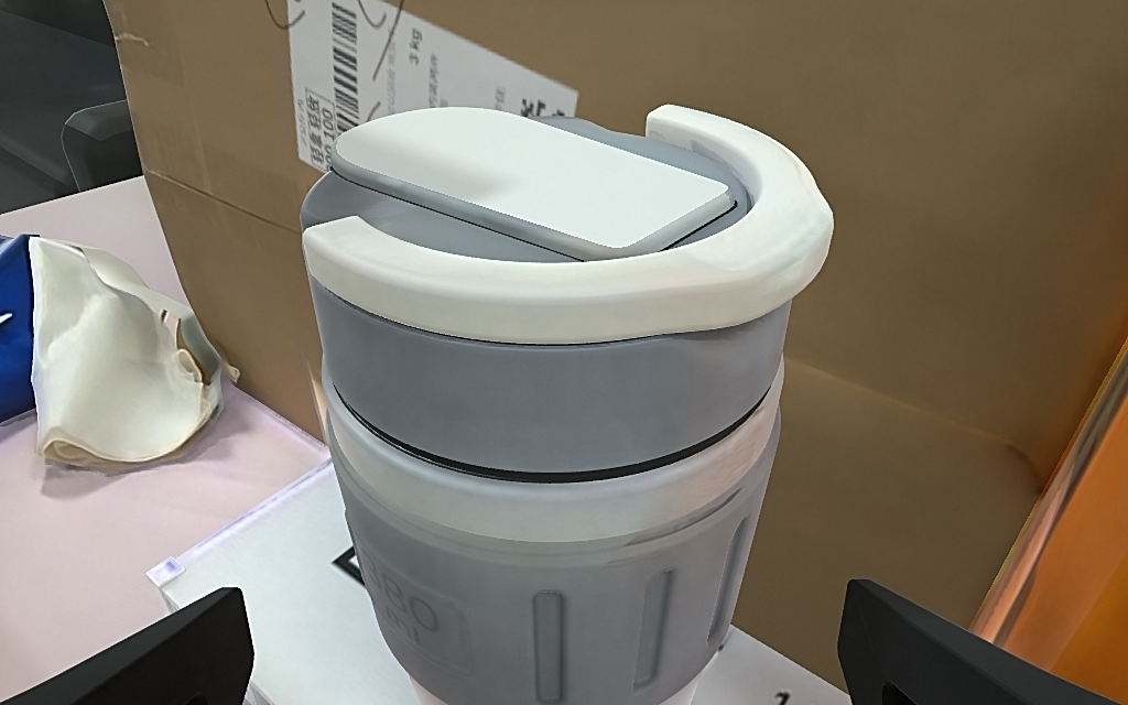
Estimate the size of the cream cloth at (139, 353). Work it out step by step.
True span ≈ 10.9 cm
Endpoints: (33, 355), (217, 352)
Span in pixels = √((217 − 33)² + (355 − 352)²) = 184 px
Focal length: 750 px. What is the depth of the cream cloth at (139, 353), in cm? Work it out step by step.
Depth = focal length × true span / span in pixels = 750 × 10.9 / 184 = 44.4 cm
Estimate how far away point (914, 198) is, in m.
0.158
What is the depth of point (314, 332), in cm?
35.4
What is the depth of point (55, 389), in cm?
41.4
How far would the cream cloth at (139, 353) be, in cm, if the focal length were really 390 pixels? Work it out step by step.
Depth = focal length × true span / span in pixels = 390 × 10.9 / 184 = 23.1 cm
